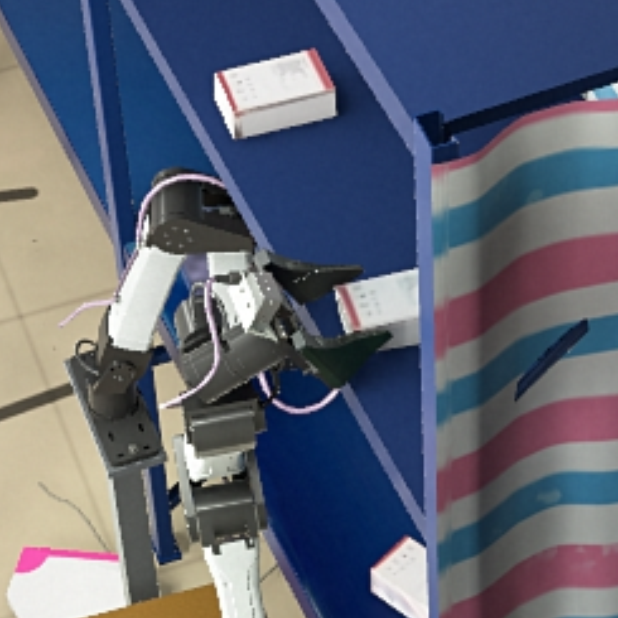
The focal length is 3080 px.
Prompt: Looking from the camera, how much further away is point x=165, y=187 than point x=422, y=470, in m? A rough figure will do. Leave out the unit.
Response: 0.6

Prompt: Out of point x=134, y=354 and point x=238, y=440, which is closer in?
Response: point x=238, y=440

Prompt: Along the camera's depth axis, how much farther is point x=377, y=505 than point x=520, y=543, in m? A rough figure will do. Leave out the unit.
Response: 0.8

Prompt: Tell me the distance between point x=134, y=354 and the white box located at x=266, y=84. In m, please. A rough figure will do. Leave out the unit.
Response: 0.6

